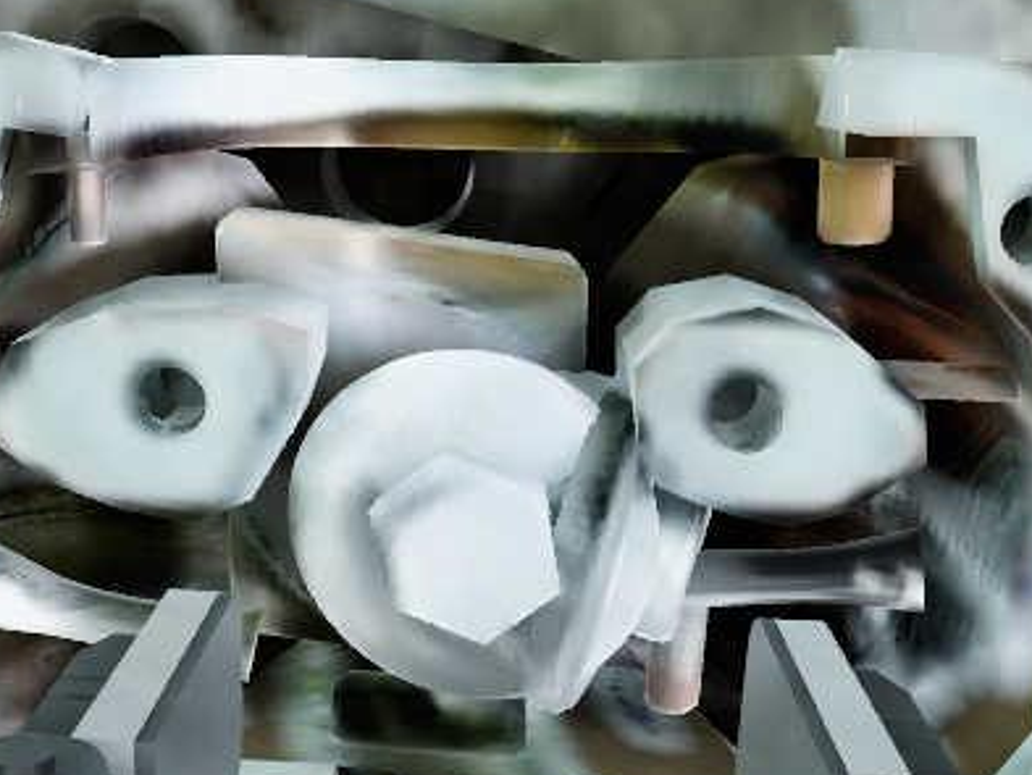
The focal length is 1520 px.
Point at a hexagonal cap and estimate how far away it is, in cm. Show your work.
Pixel: (452, 437)
Edges: (393, 674), (465, 349)
Span in the image = sqrt((465 - 393)**2 + (674 - 349)**2) = 333 px
Actual span ~ 3.8 cm
Distance from the camera = focal length * actual span / span in the image = 1520 * 3.8 / 333 = 17.3 cm
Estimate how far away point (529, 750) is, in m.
0.186
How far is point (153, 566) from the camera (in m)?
0.203
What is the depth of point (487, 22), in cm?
20.6
